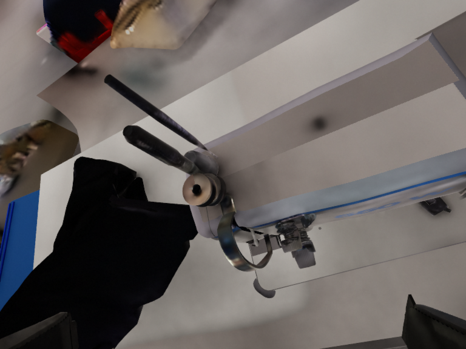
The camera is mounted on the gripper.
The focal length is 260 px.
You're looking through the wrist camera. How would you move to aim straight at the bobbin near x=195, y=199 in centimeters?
Left: 2.8 cm, up: 0.6 cm.
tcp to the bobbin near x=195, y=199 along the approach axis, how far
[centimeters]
10.4 cm.
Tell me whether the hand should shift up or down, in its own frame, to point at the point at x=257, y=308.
Down.
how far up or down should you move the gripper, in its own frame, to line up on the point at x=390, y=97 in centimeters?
Up: 7.4 cm.
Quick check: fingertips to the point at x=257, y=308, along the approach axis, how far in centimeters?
27.0 cm.
